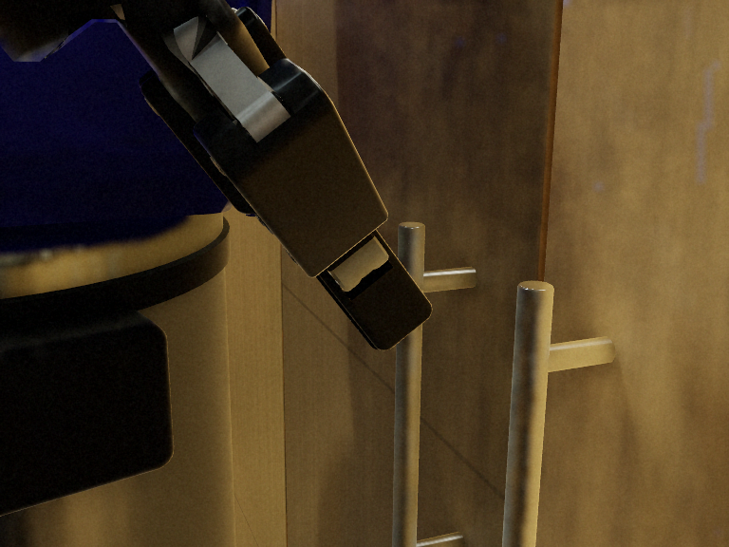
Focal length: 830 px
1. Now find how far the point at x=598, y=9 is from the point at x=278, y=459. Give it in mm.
581 millimeters
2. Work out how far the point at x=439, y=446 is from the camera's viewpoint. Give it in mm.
439 millimeters
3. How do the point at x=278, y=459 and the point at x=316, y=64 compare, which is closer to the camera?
the point at x=316, y=64
